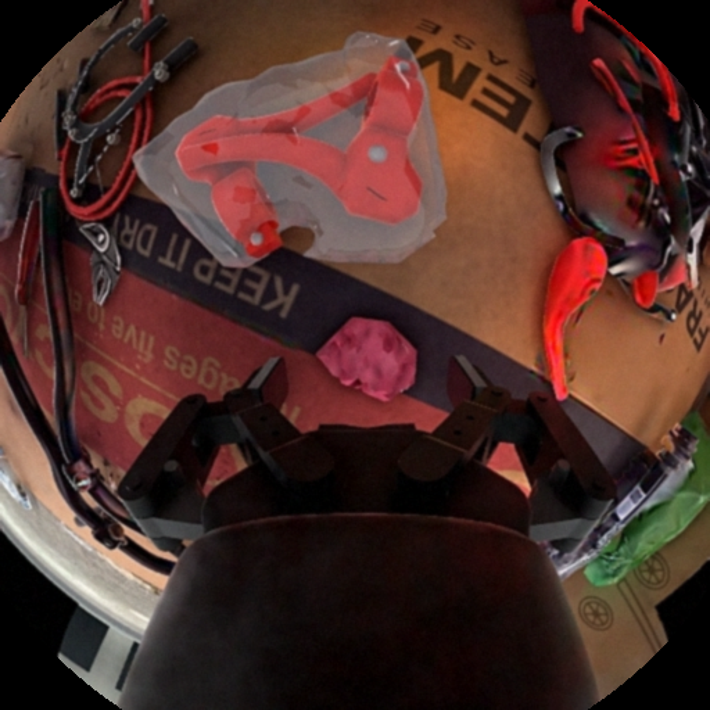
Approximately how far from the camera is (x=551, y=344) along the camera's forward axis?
16.0 centimetres

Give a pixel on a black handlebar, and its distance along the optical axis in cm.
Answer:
(53, 246), 13.0 cm

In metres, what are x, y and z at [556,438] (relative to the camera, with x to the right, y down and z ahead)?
(0.063, 0.026, 0.073)

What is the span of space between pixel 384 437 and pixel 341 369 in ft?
0.302

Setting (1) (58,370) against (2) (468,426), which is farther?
(1) (58,370)

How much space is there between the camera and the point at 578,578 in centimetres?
25.9

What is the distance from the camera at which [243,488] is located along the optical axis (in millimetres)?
64

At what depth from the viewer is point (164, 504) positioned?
0.062 meters

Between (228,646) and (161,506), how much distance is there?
65mm

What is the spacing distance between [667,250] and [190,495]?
0.876 feet

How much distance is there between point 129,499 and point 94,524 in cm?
28.3

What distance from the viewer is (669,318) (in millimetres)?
144

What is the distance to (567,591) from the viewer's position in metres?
0.263

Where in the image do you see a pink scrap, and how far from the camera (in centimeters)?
[361, 348], 16.8 centimeters

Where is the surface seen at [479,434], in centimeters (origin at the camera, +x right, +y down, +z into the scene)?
(3.4, 2.2, 7.3)

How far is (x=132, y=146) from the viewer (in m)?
0.118

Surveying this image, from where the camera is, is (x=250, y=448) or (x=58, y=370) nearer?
(x=250, y=448)

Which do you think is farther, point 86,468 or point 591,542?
point 591,542

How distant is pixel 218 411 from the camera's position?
10.5 centimetres

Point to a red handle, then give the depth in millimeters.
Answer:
(581, 257), 128 millimeters
